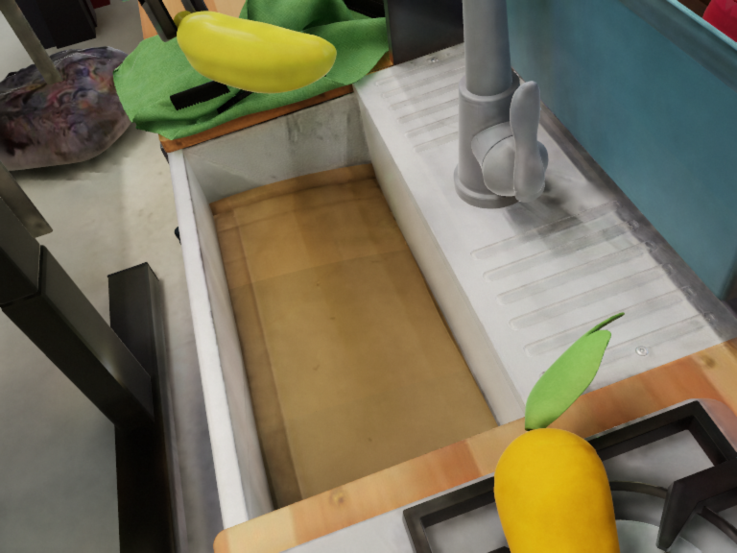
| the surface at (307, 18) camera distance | 21 inches |
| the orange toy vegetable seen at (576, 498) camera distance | 9 inches |
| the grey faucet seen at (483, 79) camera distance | 14 inches |
